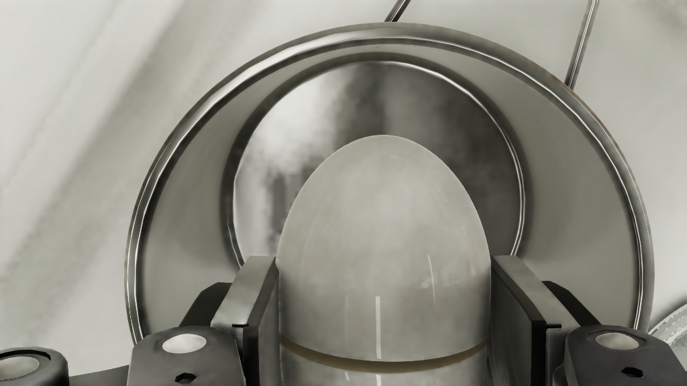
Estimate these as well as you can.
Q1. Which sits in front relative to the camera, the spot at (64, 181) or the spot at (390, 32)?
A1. The spot at (390, 32)

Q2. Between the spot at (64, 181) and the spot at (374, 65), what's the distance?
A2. 0.085 m

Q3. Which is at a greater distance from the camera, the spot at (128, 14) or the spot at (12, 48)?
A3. The spot at (12, 48)

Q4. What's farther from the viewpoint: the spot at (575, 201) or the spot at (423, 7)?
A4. The spot at (423, 7)

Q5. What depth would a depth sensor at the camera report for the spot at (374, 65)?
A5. 0.172 m

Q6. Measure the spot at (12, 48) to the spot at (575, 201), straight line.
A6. 0.155 m

